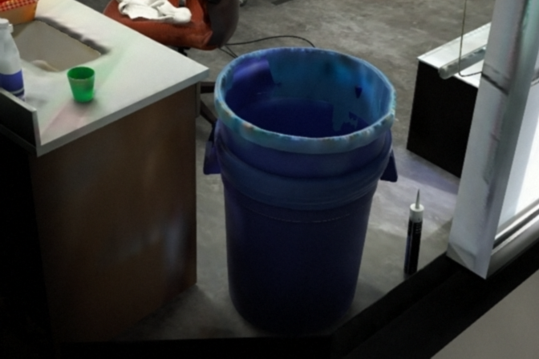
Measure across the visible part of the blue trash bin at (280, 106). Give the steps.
Real size ≈ 95.2 cm
Edge pixels: (300, 47), (300, 334)
Size in the image = 334 − 47 = 287 px
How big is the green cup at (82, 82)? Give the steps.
Real size ≈ 10.1 cm
Edge pixels: (79, 66), (87, 100)
Size in the image = √((87 − 79)² + (100 − 66)²) = 35 px
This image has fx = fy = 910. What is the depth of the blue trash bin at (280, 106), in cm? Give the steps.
Distance from the camera = focal length × real size ÷ size in the image = 910 × 95.2 ÷ 287 = 301.9 cm
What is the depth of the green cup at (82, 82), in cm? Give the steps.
Distance from the camera = focal length × real size ÷ size in the image = 910 × 10.1 ÷ 35 = 262.6 cm
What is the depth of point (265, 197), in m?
2.691
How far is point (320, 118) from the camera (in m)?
3.086
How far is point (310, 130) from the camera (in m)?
3.118
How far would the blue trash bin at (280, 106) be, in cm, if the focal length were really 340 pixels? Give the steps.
Distance from the camera = focal length × real size ÷ size in the image = 340 × 95.2 ÷ 287 = 112.8 cm
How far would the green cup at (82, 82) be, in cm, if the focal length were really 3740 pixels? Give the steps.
Distance from the camera = focal length × real size ÷ size in the image = 3740 × 10.1 ÷ 35 = 1079.3 cm
